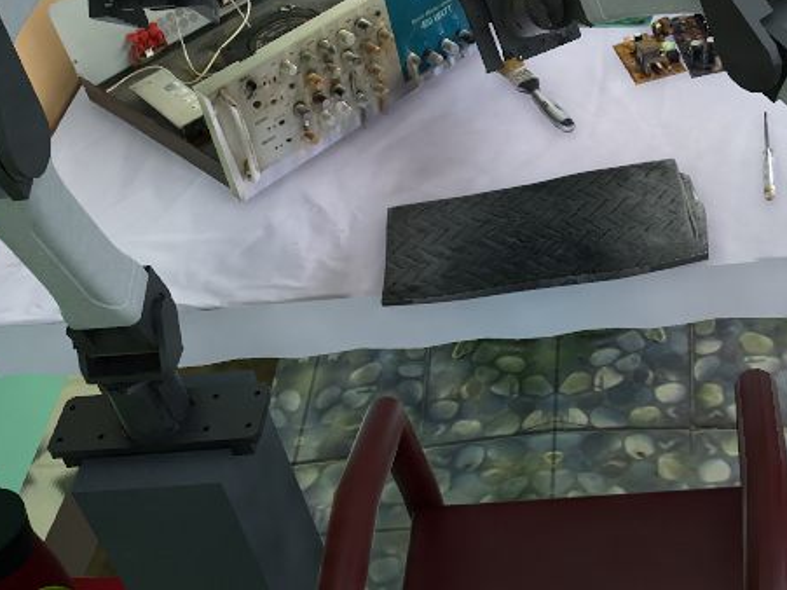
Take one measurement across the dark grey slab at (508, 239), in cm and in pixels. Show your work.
Physical span ≈ 32.5 cm
Opposite edges: (385, 259), (704, 208)
Span in the image = √((704 − 385)² + (259 − 208)²) = 323 px
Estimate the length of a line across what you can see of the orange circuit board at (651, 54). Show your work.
Physical span ≈ 6.3 cm
Opposite edges: (623, 62), (675, 48)
Span in the image = √((675 − 623)² + (62 − 48)²) = 54 px
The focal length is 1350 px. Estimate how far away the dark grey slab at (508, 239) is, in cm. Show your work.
Depth = focal length × physical span / span in the image = 1350 × 32.5 / 323 = 135.8 cm
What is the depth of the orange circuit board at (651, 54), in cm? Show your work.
Depth = focal length × physical span / span in the image = 1350 × 6.3 / 54 = 157.5 cm
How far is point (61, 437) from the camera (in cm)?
123.3
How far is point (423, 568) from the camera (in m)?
1.33
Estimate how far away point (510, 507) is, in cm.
137.5
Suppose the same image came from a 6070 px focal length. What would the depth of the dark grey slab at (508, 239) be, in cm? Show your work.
Depth = focal length × physical span / span in the image = 6070 × 32.5 / 323 = 610.8 cm
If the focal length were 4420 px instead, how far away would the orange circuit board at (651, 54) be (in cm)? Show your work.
Depth = focal length × physical span / span in the image = 4420 × 6.3 / 54 = 515.7 cm
